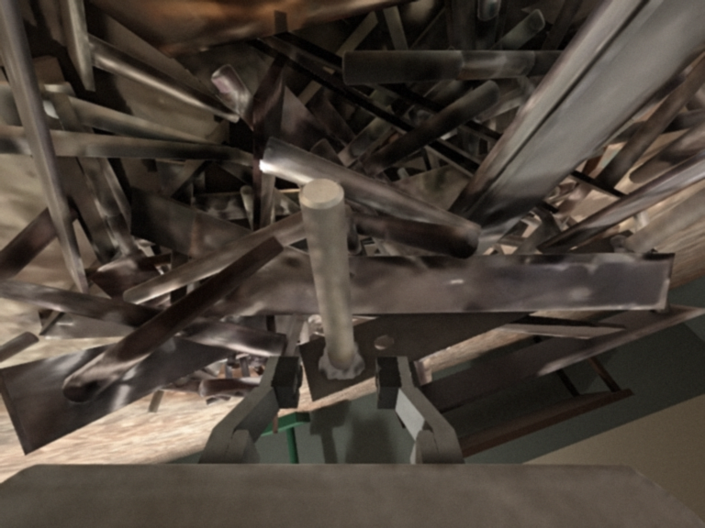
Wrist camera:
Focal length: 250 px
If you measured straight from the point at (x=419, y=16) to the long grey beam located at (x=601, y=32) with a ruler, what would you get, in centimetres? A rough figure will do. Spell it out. Seventeen centimetres
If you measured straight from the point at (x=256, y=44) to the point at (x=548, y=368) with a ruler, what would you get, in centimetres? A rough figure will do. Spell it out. Thirty-five centimetres
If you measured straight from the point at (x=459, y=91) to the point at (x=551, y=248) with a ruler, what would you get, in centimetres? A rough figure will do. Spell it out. Fifteen centimetres
